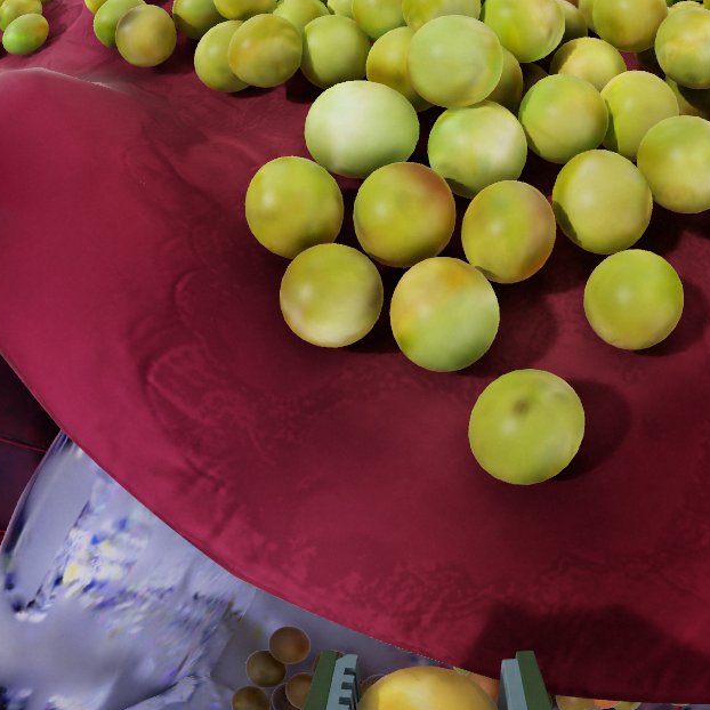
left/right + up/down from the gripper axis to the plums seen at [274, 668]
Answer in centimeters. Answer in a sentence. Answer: In the gripper's own frame, pointing the fingers straight at the plums seen at [274, 668] calls for a shift of 12.0 cm left and 22.3 cm down.
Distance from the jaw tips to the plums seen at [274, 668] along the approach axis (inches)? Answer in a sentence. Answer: Moving straight along its axis, the tool tip reaches the level of the plums seen at [274, 668] after 8.3 in.
